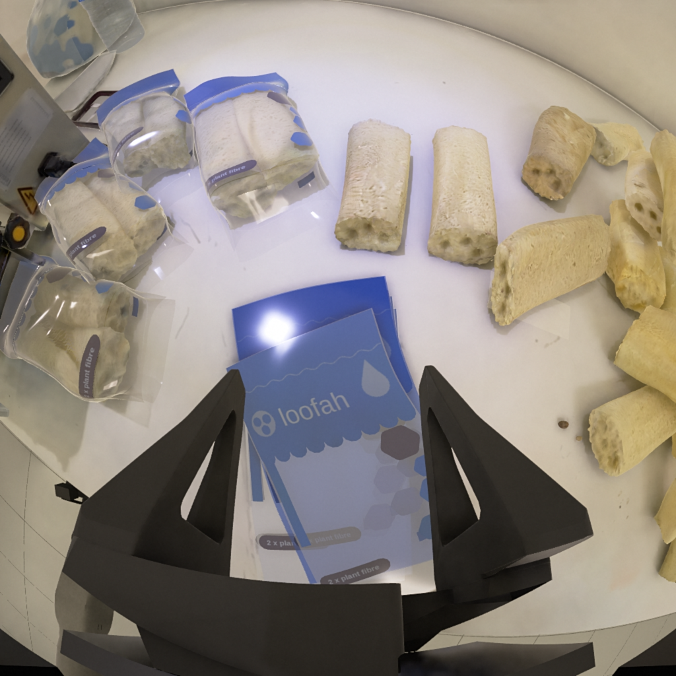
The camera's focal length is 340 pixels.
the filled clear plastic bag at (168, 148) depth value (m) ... 0.28
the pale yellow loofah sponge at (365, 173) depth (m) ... 0.27
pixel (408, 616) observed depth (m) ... 0.07
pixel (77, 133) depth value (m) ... 0.29
